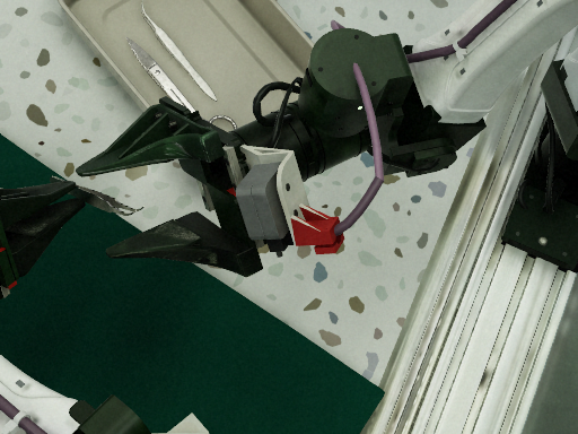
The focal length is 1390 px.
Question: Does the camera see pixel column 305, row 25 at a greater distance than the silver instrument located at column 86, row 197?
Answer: Yes.

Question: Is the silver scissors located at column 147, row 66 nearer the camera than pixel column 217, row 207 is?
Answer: No.

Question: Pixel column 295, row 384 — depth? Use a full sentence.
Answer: The estimated depth of pixel column 295, row 384 from the camera is 1.165 meters.

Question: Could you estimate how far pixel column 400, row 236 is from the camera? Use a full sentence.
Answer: The range from the camera to pixel column 400, row 236 is 1.239 meters.

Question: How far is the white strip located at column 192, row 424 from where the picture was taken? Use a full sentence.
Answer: From the viewpoint of this photo, the white strip located at column 192, row 424 is 1.137 meters away.

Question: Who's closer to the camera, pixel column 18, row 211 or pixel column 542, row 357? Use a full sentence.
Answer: Checking pixel column 18, row 211 against pixel column 542, row 357, the one with less depth is pixel column 18, row 211.

